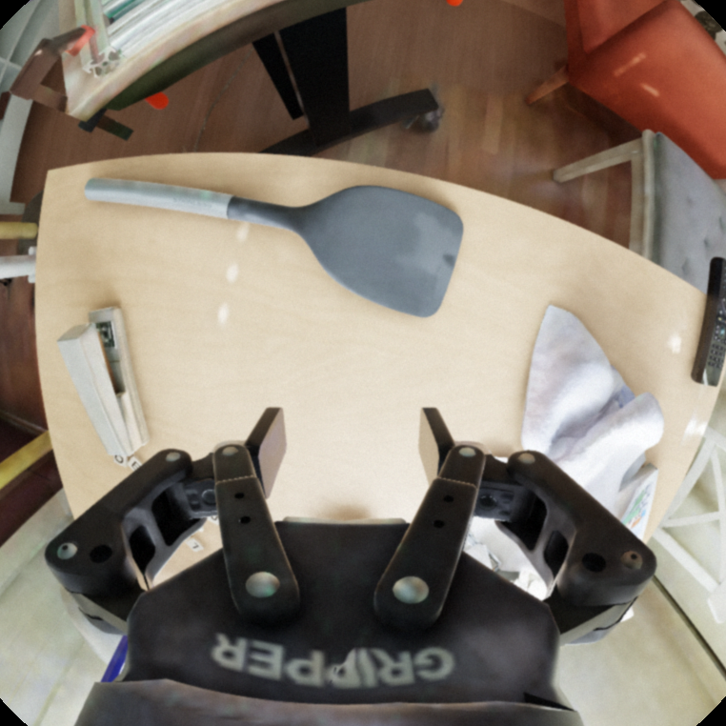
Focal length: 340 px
- distance from camera to the chair seen at (644, 203) (centimetres): 51.1
- the spot at pixel (519, 49) vs the stapler seen at (103, 388) nearer: stapler seen at (103, 388)
- farther from viewpoint the spatula seen at (397, 270) vs the spot at pixel (569, 148): spot at pixel (569, 148)
- closest between the spot at pixel (481, 40) and the cloth towel seen at (597, 453): cloth towel seen at (597, 453)
